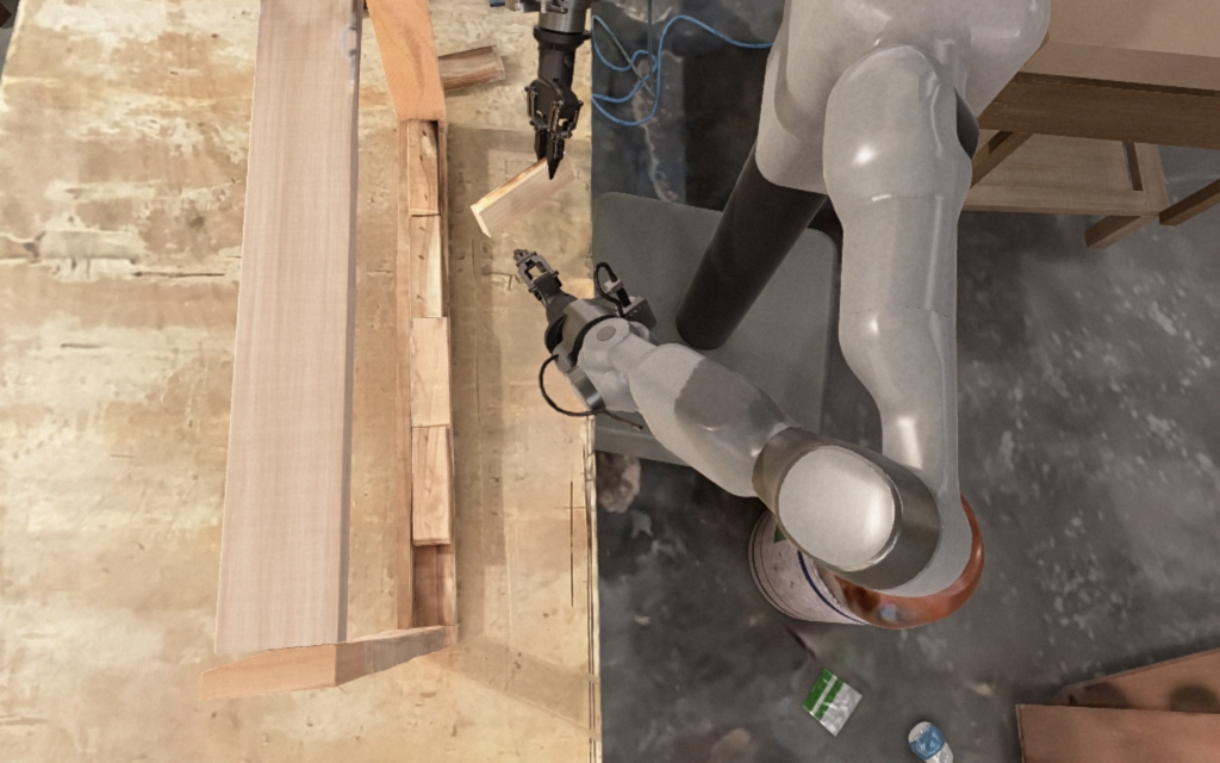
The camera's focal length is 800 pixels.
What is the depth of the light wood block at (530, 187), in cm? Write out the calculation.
Actual size ≈ 16.0 cm
Edges: (478, 223), (569, 161)
Size in pixels = √((569 - 478)² + (223 - 161)²) = 110 px
Distance from the camera = focal length · actual size / size in pixels = 800 · 16.0 / 110 = 116.4 cm
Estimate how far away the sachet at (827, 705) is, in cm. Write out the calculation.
Actual size ≈ 10.3 cm
Edges: (818, 720), (843, 682)
Size in pixels = √((843 - 818)² + (720 - 682)²) = 45 px
Distance from the camera = focal length · actual size / size in pixels = 800 · 10.3 / 45 = 183.1 cm
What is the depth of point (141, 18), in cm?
128.0
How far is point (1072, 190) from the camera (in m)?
1.96
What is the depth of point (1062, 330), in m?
2.12
